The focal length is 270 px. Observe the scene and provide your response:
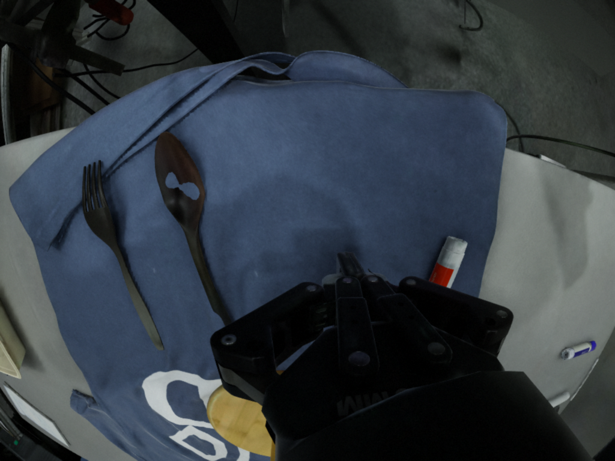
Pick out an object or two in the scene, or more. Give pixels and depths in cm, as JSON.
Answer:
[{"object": "dark plastic spoon", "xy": [167, 151], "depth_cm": 15.6}, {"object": "black plastic fork", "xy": [98, 225], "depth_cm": 15.7}, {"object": "red marker", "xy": [443, 276], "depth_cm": 17.6}, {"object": "blue marker", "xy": [575, 350], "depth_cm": 23.0}]

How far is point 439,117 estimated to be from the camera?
160 mm

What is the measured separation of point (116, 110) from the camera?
0.478 feet

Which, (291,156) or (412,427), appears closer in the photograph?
(412,427)

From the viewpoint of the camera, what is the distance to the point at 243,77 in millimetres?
175

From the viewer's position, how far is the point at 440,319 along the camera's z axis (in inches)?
4.29

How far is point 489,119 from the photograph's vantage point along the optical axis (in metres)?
0.157

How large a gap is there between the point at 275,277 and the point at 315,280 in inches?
1.13

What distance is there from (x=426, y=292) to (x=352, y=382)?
0.065 meters

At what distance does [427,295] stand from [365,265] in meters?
0.077

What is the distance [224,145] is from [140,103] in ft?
0.238

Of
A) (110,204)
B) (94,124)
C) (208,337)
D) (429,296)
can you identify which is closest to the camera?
(429,296)

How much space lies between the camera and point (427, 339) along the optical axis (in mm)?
77

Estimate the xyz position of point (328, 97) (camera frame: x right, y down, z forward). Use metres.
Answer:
(0.014, -0.085, 0.156)

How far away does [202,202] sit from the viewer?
0.169 meters

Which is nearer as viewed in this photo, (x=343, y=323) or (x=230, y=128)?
(x=343, y=323)

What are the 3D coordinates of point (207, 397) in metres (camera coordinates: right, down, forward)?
(-0.103, 0.172, 0.224)

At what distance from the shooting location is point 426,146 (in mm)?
166
